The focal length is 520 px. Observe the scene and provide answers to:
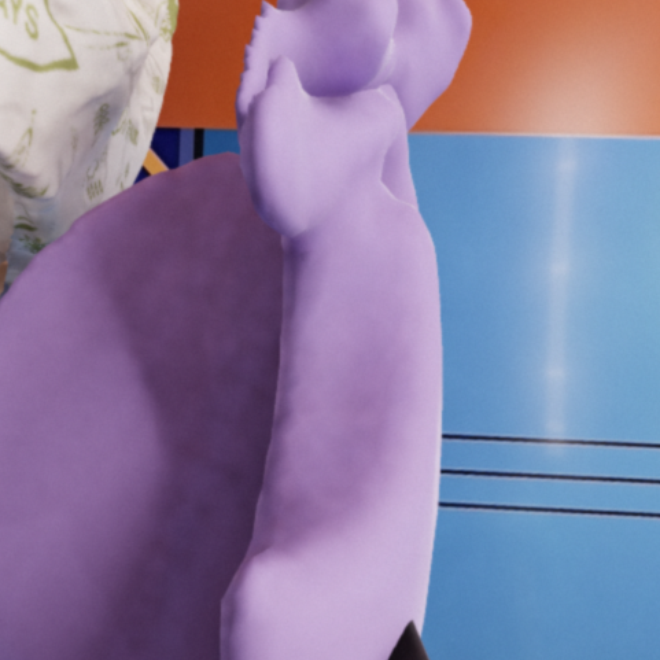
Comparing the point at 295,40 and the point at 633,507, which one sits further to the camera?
the point at 633,507

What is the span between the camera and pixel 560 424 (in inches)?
21.40

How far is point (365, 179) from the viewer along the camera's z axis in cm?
11.1

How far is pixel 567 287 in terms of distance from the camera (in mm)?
547

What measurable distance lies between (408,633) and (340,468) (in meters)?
0.03

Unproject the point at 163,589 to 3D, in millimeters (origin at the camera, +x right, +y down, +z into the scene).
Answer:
(-40, 63, 125)

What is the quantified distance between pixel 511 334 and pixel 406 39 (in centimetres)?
45.5

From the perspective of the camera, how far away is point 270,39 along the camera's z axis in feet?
0.26

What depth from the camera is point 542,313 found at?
1.795ft

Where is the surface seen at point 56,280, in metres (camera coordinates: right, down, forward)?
(-0.092, -0.017, 0.177)

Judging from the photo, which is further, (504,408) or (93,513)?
(504,408)

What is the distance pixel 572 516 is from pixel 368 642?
55.7 cm

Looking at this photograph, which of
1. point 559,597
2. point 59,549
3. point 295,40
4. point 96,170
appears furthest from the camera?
point 559,597

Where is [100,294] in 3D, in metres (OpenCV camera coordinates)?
(-0.077, -0.012, 0.175)

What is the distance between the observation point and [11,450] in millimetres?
142

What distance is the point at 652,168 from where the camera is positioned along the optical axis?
545mm

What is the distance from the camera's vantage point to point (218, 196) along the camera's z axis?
0.677 ft

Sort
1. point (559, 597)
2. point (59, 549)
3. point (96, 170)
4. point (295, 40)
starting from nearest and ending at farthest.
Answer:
point (295, 40) < point (59, 549) < point (96, 170) < point (559, 597)

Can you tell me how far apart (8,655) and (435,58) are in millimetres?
179

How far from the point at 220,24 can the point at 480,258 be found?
1.232 ft

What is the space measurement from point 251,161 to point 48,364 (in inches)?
4.96

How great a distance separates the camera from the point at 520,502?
54.2cm

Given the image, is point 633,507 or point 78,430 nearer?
point 78,430
